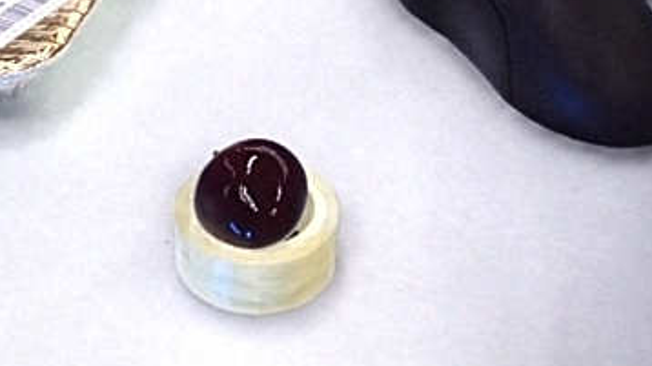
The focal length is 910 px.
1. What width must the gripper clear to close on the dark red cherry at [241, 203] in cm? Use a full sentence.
In reality, the dark red cherry at [241, 203] is 2.8 cm wide.
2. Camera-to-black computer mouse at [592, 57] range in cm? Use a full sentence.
The range from the camera to the black computer mouse at [592, 57] is 27.0 cm.
